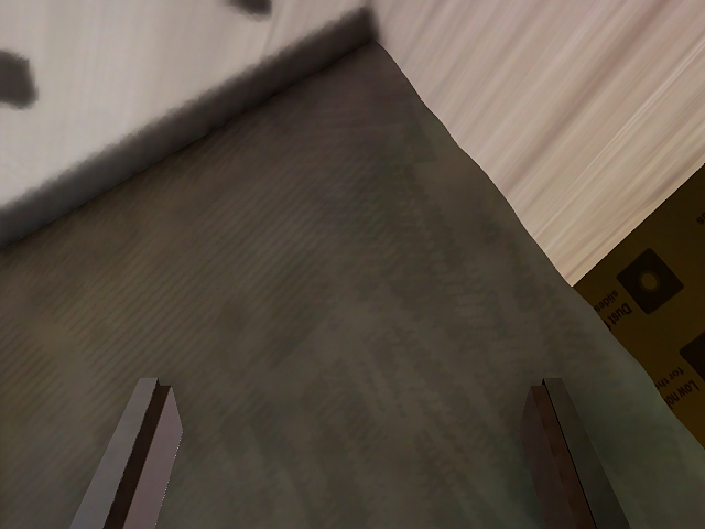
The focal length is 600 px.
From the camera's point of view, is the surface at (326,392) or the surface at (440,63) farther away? The surface at (440,63)
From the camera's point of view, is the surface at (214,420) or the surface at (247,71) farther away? The surface at (247,71)
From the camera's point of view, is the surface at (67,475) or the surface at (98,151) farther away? The surface at (98,151)
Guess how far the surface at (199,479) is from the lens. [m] 0.161 m
